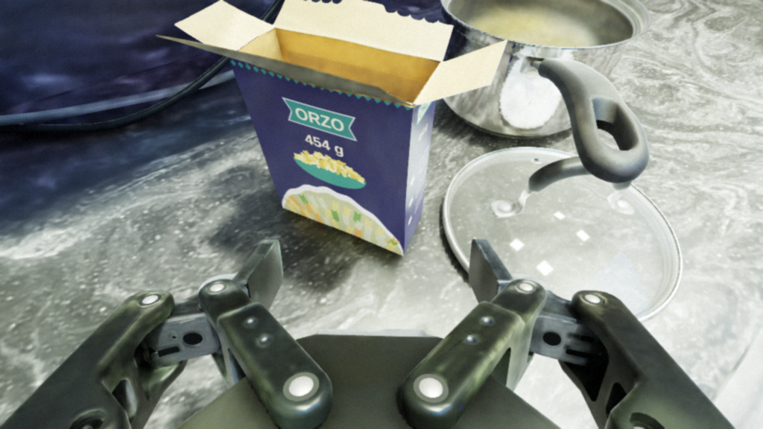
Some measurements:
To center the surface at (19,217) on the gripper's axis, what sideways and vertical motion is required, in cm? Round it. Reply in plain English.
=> Aligning the claw with the surface at (19,217) in the gripper's own frame takes 29cm to the left and 3cm down.
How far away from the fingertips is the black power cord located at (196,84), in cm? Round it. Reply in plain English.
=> Distance from the fingertips to the black power cord located at (196,84): 32cm.
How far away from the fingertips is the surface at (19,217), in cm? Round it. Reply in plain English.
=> Distance from the fingertips to the surface at (19,217): 31cm.
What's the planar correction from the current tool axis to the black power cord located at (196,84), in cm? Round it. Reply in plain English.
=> Move the gripper 20cm to the left and 7cm up.
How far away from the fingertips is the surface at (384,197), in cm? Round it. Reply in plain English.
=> Distance from the fingertips to the surface at (384,197): 5cm.
